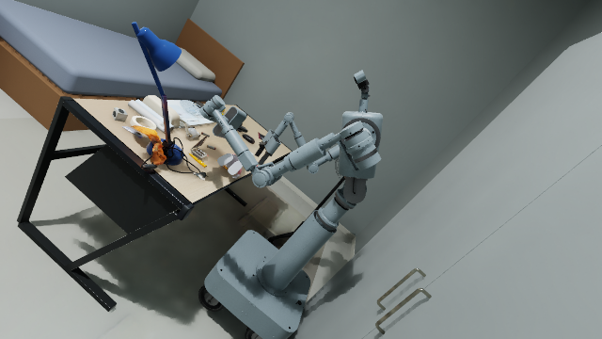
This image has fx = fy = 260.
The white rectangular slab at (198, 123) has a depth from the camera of 156 cm.
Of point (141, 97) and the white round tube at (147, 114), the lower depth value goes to the white round tube at (147, 114).
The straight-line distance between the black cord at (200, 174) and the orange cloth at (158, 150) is 20 cm.
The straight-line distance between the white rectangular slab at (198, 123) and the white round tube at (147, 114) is 32 cm.
